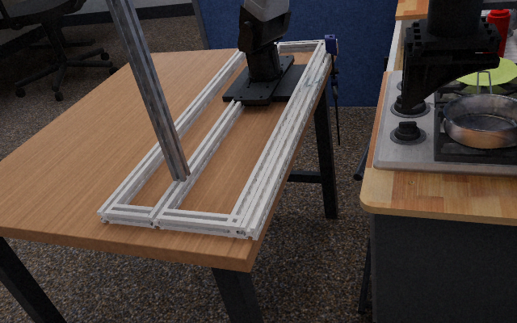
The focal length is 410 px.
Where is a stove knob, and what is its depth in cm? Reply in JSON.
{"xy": [405, 127], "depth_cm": 58.3}
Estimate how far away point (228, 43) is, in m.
1.711
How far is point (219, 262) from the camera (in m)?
0.497
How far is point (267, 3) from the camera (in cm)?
68.2
